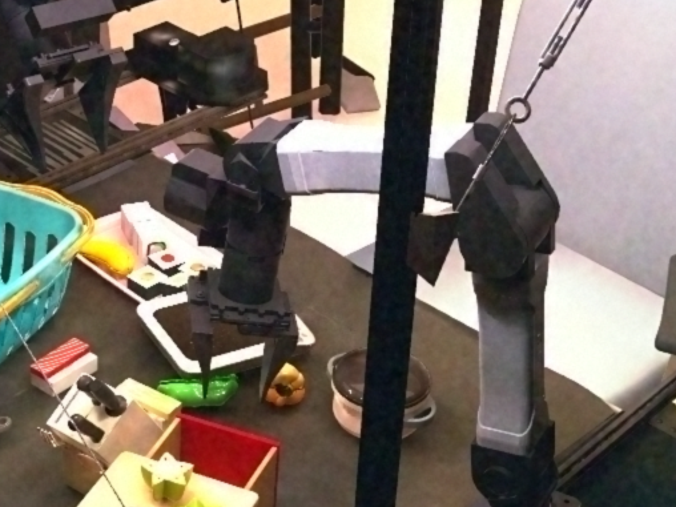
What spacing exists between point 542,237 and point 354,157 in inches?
7.27

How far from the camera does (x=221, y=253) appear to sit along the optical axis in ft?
6.814

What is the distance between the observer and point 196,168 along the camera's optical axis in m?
1.540

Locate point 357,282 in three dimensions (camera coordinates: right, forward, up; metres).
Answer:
(0.025, 2.042, -0.038)

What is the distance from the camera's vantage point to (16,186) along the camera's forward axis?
76.35 inches

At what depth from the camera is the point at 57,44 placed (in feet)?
5.613

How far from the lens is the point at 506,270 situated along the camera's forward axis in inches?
54.69

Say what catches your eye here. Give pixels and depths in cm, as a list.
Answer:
- green toy star fruit [165, 479]: 149.1 cm
- toy banana [93, 252]: 201.7 cm

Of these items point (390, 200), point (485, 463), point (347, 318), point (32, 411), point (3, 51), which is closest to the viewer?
point (390, 200)

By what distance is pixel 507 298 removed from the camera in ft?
4.667

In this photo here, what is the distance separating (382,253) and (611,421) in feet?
3.175

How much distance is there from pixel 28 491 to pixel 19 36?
1.598 feet

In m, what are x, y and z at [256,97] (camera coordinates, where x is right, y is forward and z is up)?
(-0.126, 2.438, 0.239)

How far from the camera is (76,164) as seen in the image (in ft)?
7.255

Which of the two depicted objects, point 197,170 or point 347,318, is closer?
point 197,170

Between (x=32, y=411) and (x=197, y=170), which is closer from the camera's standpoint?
(x=197, y=170)

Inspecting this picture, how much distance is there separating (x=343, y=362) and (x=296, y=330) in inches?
8.70

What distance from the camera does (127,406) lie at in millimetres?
1595
